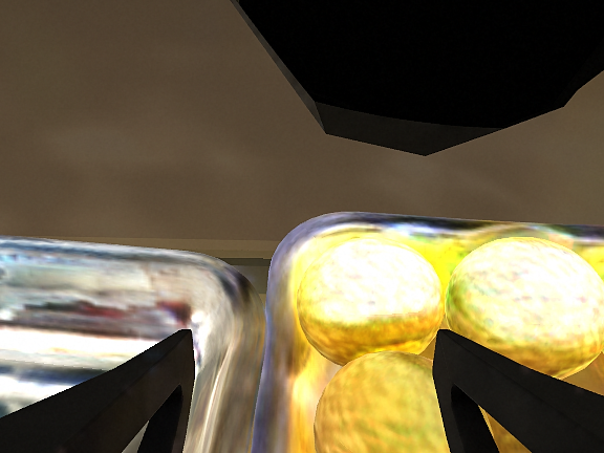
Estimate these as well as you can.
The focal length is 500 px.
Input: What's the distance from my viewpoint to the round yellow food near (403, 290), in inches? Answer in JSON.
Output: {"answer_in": 6.9}
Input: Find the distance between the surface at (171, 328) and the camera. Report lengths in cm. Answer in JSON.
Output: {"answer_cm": 20.6}
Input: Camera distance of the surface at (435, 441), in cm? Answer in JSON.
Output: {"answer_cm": 13.7}
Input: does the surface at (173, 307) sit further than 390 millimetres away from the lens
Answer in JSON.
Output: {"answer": false}
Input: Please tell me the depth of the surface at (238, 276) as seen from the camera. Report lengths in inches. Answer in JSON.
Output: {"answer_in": 7.7}
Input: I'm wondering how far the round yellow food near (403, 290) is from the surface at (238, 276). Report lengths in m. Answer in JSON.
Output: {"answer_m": 0.064}
